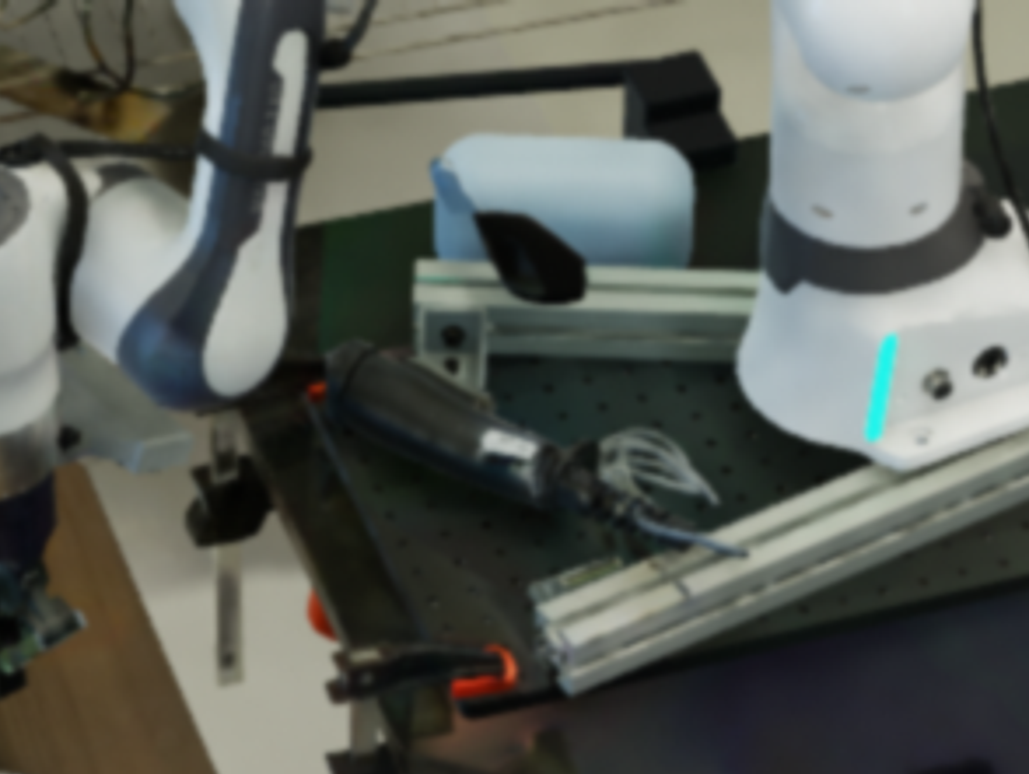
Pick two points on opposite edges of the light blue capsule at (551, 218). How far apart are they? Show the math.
Real span ~ 15.5 cm
Opposite edges: (434, 218), (693, 218)
Span in pixels = 693 - 434 = 259 px
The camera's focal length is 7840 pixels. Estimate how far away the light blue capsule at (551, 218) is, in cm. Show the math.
Distance from the camera = focal length * real span / span in pixels = 7840 * 15.5 / 259 = 469.2 cm
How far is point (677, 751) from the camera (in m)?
4.45
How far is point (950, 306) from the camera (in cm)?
452.1
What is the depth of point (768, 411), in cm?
457.3
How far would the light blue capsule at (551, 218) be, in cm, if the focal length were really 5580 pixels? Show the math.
Distance from the camera = focal length * real span / span in pixels = 5580 * 15.5 / 259 = 333.9 cm
